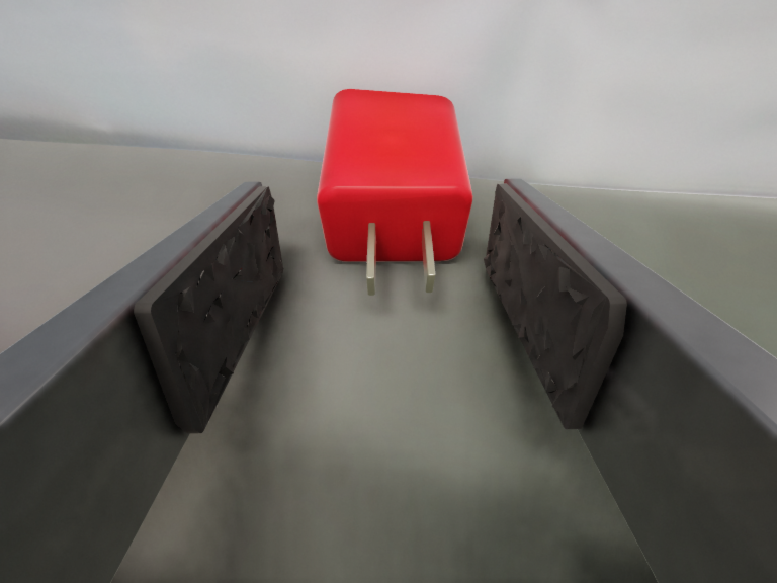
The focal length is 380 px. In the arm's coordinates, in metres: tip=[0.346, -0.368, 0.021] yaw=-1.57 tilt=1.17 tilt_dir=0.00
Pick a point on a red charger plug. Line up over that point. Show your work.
Red charger plug: pixel (398, 156)
Spot straight below the gripper: (384, 261)
Error right in the image ≈ 0.004 m
Error up in the image ≈ 0.011 m
Image right, in the arm's axes = (cos(yaw), sin(yaw)) = (cos(-1.57), sin(-1.57)) = (0.001, -1.000)
Image up, in the arm's axes = (-sin(yaw), cos(yaw)) = (1.000, 0.001)
Move = error right * image right + error up * image up = 0.004 * (0.001, -1.000) + 0.011 * (1.000, 0.001) = (0.011, -0.004) m
Target = tip + move = (0.346, -0.368) + (0.011, -0.004) = (0.357, -0.372) m
Distance to move = sqrt(0.011^2 + (-0.004)^2) = 0.012 m
Lined up already (within 0.02 m)? 0.012 < 0.02, so yes
